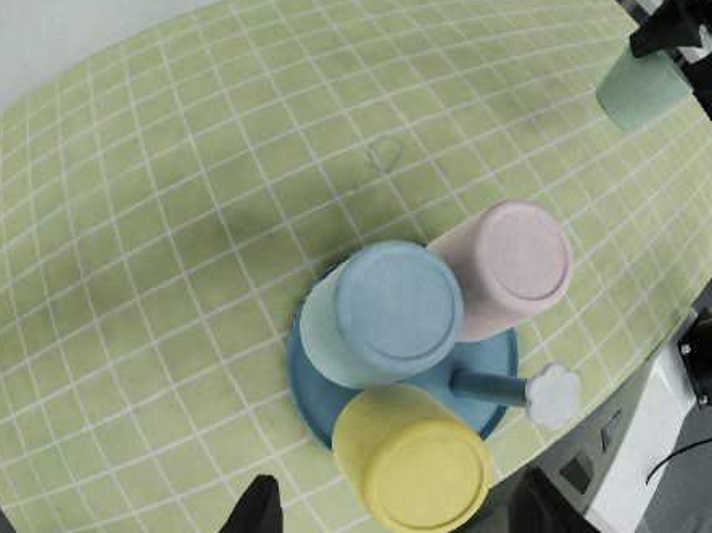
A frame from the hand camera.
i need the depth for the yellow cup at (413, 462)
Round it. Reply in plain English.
It's 5 in away.
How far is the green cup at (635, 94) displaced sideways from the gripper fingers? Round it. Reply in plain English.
Roughly 9 in right.
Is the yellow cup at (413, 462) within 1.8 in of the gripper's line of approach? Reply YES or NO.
YES.
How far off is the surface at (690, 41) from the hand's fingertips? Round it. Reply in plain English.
About 13 in straight-line.
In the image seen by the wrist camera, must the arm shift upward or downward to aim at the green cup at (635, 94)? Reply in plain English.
Move up in the image.
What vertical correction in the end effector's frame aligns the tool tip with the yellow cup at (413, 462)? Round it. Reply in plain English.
Move 1 in down.
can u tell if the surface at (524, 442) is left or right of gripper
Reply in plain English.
Right, no doubt.
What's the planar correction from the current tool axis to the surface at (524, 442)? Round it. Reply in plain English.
You'd move 5 in right and 6 in down.
